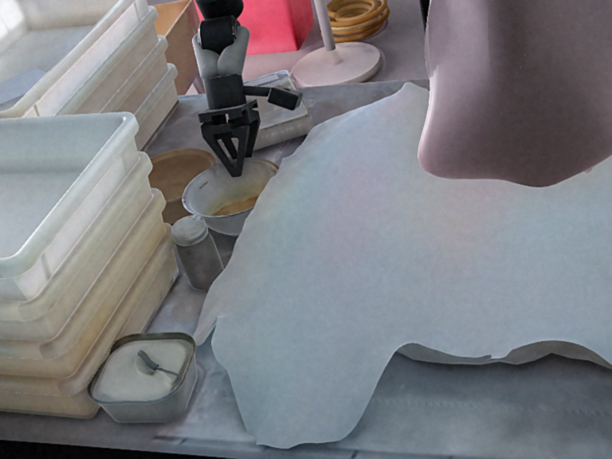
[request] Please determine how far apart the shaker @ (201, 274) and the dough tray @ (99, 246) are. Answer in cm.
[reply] 17.7 centimetres
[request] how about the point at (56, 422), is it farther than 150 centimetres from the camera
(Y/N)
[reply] N
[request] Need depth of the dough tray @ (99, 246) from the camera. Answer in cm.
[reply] 106.3 centimetres
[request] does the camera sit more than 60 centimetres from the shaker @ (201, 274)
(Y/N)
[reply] Y
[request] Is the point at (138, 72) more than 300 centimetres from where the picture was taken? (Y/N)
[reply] N
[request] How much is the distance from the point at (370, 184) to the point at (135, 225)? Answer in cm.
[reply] 29.9 centimetres
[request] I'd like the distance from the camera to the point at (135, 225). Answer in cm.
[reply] 113.3 centimetres
